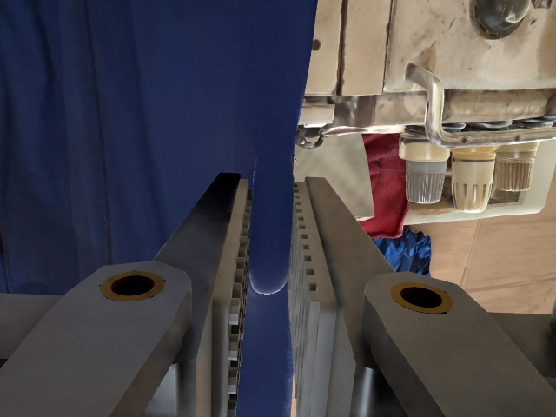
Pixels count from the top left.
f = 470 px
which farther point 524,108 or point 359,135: point 359,135
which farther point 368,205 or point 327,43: point 368,205
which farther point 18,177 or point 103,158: point 18,177
